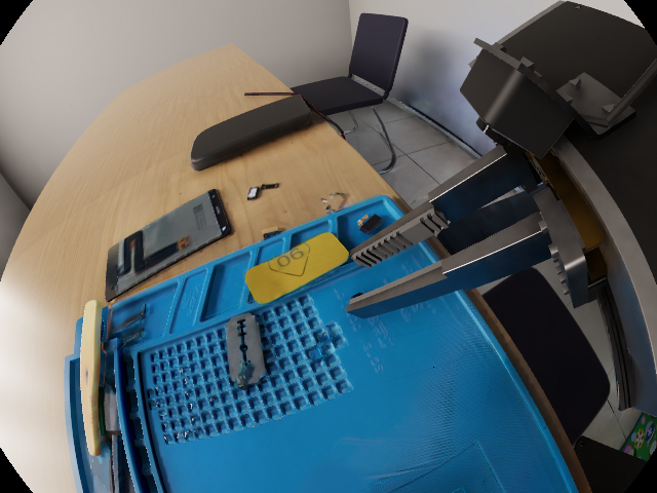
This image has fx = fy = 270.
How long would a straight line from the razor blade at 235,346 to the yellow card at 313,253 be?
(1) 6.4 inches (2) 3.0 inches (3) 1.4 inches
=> 2
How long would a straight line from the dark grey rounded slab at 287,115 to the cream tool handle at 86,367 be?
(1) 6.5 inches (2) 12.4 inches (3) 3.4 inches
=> 2
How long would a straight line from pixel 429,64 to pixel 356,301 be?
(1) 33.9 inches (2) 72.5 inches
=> 2
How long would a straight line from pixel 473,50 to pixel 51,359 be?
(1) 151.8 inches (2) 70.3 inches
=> 2
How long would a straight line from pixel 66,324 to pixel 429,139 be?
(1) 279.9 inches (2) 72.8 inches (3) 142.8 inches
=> 2
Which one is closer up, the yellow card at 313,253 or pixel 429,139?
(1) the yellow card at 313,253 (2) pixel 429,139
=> 1
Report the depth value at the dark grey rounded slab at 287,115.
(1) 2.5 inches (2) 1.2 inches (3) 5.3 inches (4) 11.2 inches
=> 4
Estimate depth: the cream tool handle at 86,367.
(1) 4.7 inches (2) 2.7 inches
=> 1
